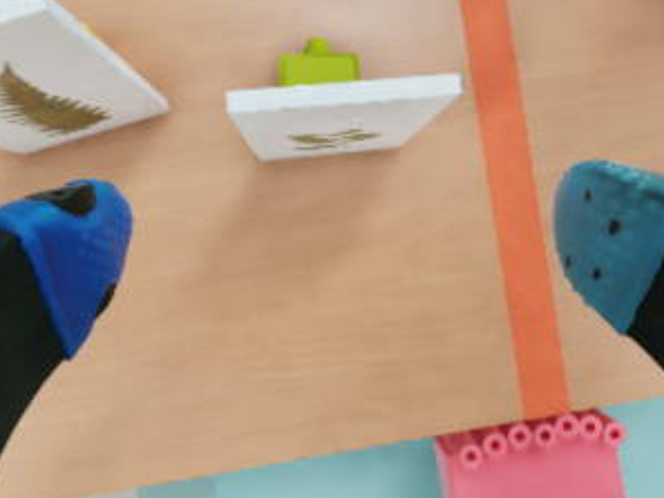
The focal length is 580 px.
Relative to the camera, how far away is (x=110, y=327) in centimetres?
24.2

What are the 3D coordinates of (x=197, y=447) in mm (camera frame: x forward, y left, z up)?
(248, 57, -83)

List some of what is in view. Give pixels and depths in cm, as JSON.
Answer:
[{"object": "white leaf card", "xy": [318, 88], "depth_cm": 14.5}]

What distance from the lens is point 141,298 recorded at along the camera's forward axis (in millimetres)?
243

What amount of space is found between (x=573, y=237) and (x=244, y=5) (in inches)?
7.12

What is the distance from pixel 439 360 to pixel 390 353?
0.021 meters

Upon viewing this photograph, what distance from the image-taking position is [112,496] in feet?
3.243

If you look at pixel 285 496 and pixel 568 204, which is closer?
pixel 568 204

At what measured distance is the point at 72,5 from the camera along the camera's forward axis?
234 mm

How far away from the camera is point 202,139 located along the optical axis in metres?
0.241

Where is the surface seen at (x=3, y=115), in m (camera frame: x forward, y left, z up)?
(0.185, 0.108, 0.044)

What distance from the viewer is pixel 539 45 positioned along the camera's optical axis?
0.247 m

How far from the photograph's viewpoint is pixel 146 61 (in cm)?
23.7

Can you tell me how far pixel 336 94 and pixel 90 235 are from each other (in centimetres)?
7.3

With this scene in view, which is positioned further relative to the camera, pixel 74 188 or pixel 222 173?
pixel 222 173

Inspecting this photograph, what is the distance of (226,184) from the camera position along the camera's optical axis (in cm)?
24.2
